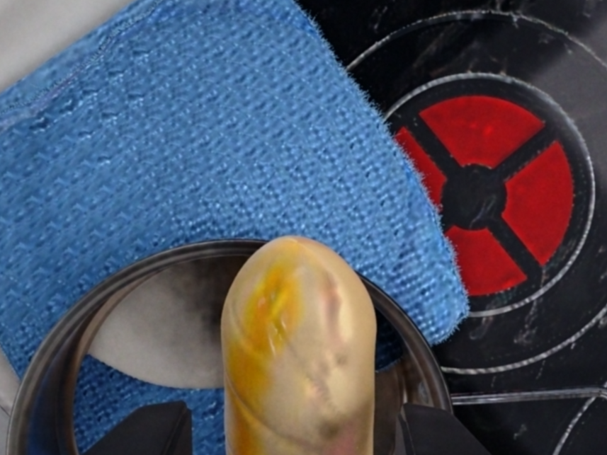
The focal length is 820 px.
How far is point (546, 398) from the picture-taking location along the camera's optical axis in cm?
17.9

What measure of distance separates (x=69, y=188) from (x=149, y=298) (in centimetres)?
3.3

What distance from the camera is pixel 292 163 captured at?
19.9cm

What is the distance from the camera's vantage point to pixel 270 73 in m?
0.195

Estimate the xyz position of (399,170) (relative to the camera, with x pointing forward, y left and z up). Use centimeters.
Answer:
(19.8, -2.3, 1.4)

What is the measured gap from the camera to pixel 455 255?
8.14 inches

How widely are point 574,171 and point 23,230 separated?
137mm

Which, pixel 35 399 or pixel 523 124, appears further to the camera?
pixel 523 124

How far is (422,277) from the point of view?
0.201 meters

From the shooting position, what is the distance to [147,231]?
0.202m

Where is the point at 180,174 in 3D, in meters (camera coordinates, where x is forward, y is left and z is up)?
(0.200, 0.030, 0.013)

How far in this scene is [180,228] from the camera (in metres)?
0.202

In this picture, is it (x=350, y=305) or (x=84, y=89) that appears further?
(x=84, y=89)

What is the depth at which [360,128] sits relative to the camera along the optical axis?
0.646ft

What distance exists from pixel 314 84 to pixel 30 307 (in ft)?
0.288

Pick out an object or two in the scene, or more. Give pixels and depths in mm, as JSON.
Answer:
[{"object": "bread", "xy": [303, 394], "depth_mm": 153}]

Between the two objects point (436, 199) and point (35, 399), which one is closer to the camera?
point (35, 399)

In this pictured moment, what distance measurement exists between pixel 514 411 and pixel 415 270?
0.157 feet
